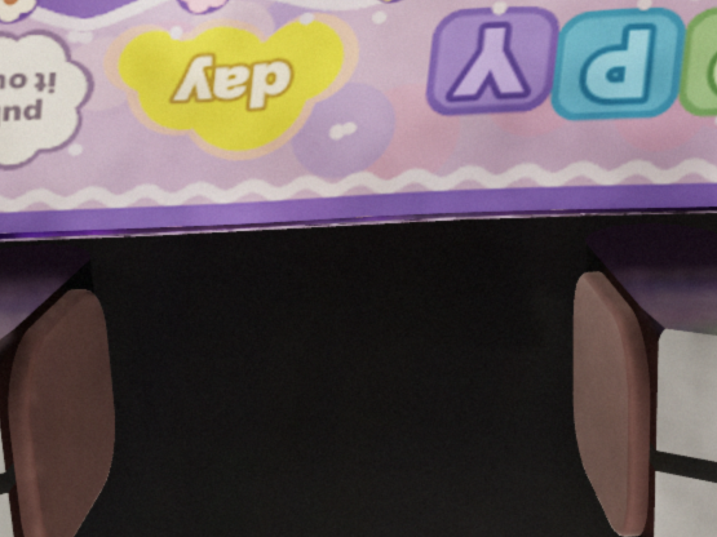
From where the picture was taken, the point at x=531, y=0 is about 15 cm away.
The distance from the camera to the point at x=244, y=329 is 20 cm.
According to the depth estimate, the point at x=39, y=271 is 15 cm from the camera.
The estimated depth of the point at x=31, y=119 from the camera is 15 cm.
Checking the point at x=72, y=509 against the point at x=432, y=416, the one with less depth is the point at x=72, y=509.
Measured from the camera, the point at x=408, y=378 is 20 cm away.
